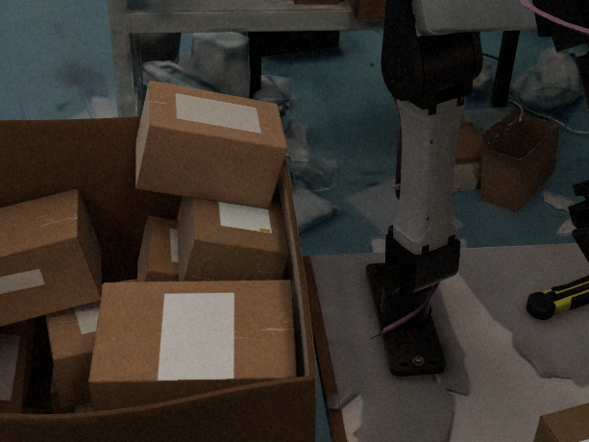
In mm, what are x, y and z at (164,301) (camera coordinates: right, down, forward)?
(-175, 108, 1331)

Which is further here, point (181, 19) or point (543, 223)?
point (543, 223)

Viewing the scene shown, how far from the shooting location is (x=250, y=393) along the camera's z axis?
1.098 metres

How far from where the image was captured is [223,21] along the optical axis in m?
2.263

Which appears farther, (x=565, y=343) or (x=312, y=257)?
(x=312, y=257)

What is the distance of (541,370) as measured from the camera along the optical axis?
1224mm

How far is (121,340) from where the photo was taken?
127.5 centimetres

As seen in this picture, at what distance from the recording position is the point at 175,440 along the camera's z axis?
1119mm

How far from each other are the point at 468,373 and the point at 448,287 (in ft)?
0.513

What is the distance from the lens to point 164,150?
1.392 metres

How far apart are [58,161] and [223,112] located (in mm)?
289

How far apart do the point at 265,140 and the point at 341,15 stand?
3.144ft

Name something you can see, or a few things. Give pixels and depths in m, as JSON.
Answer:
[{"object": "parcel", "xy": [5, 244], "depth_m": 1.482}]

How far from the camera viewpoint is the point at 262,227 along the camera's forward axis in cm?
143.3

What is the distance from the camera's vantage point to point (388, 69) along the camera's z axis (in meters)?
1.052

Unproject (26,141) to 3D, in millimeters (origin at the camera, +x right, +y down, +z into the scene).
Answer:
(-411, -122, 1518)

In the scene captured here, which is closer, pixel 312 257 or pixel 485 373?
pixel 485 373

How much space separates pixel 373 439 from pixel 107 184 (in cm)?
67.1
